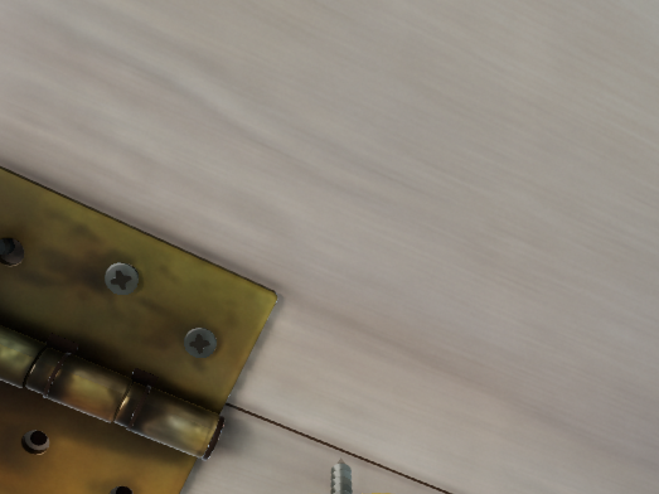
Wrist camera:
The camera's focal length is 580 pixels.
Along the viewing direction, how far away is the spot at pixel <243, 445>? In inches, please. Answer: ~5.9 in
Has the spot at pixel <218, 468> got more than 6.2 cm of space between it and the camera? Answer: Yes
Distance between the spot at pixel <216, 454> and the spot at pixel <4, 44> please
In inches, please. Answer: ~4.3 in
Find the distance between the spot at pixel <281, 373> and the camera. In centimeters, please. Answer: ~14.6 cm
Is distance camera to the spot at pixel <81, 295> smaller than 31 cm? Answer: Yes
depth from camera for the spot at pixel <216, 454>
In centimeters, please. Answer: ~14.9 cm
